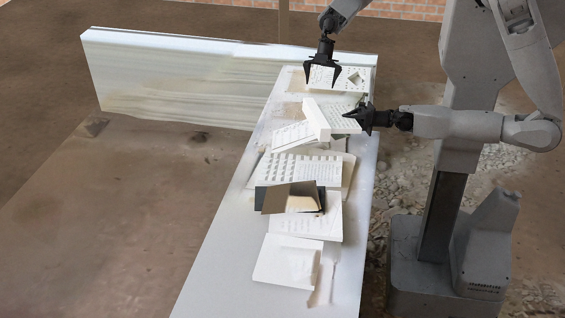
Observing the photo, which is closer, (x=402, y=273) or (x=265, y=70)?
(x=402, y=273)

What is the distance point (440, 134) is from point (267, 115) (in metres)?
0.677

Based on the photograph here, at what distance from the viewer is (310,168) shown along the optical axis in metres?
1.782

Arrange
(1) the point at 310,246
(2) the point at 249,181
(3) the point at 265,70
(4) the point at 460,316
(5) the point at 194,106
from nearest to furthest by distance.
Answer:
(1) the point at 310,246 → (2) the point at 249,181 → (4) the point at 460,316 → (3) the point at 265,70 → (5) the point at 194,106

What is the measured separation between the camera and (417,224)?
2673mm

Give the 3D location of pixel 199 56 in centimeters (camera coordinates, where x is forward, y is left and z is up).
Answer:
(330.9, 51.7, 63.9)

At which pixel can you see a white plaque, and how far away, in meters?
(333, 232), 1.529 meters

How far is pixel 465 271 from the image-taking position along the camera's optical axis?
7.448 ft

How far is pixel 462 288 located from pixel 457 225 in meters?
0.309

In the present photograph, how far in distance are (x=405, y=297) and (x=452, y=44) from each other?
1160 mm

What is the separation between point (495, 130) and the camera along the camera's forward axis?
166.7 centimetres

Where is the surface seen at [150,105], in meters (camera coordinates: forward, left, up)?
(3.616, 0.903, 0.366)

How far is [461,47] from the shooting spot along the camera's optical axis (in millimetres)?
1795

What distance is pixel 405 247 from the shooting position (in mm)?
2546

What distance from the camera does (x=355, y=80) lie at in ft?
7.583

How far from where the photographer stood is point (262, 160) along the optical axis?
185.3cm

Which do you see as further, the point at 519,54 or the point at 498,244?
the point at 498,244

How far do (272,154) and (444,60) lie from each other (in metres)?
0.678
